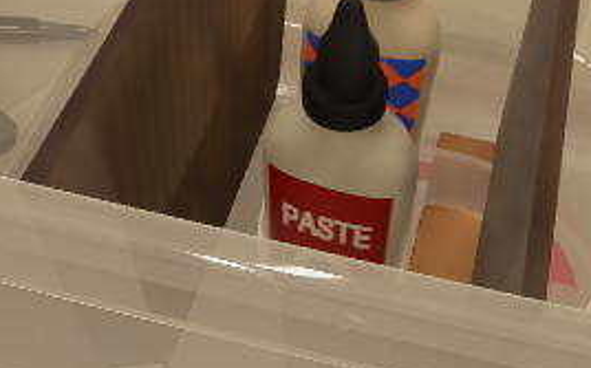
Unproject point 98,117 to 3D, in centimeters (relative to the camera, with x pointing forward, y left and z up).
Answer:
(17.1, 3.5, 1.2)

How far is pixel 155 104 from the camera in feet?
0.665

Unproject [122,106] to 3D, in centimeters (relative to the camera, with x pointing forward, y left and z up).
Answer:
(18.3, 3.3, 1.5)

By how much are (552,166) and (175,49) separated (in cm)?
8.9

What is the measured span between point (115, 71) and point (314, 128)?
2.65 inches

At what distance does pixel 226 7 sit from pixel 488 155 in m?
0.123

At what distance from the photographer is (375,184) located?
0.235m

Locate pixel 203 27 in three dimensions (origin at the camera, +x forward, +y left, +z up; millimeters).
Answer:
(227, 21, 37)

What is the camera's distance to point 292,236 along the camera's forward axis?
0.860 ft

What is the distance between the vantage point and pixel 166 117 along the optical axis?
0.213 m

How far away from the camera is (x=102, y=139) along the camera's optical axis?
17.6 centimetres

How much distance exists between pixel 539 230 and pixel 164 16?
90mm

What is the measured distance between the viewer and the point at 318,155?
234 millimetres

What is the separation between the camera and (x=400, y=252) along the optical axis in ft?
0.854

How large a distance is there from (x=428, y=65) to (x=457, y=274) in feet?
0.218

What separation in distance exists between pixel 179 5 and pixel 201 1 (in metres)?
0.017

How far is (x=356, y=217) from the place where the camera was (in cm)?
24.5

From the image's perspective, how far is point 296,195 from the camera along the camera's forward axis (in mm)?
247
